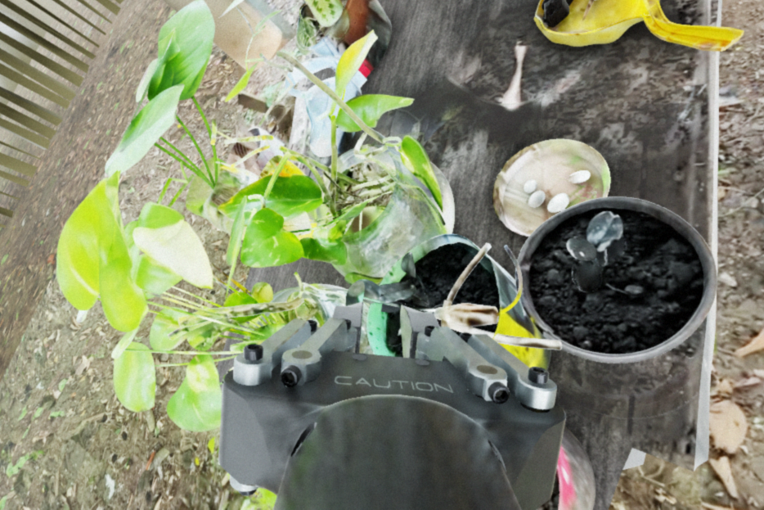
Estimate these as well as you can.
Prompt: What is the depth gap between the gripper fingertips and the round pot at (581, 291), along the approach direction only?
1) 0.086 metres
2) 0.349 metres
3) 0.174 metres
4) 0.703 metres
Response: 1

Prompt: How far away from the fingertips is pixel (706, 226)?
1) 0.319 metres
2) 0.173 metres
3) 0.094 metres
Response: 1

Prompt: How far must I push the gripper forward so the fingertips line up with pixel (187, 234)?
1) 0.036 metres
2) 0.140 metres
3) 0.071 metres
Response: 2

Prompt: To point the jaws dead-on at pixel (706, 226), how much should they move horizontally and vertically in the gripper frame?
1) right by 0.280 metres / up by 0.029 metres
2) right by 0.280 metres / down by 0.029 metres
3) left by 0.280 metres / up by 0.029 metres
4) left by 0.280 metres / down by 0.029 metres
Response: 1

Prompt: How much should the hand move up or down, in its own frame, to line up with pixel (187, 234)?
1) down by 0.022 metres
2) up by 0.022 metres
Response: 2

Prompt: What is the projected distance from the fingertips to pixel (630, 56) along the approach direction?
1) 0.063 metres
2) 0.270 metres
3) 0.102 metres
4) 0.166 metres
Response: 2

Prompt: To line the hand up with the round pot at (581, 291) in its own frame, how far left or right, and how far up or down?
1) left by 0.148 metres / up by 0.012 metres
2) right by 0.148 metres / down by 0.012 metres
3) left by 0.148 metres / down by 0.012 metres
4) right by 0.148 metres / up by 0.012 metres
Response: 2

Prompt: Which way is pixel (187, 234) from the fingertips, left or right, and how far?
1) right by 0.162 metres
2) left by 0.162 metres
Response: 2

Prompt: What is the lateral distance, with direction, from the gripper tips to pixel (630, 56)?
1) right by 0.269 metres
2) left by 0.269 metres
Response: 1

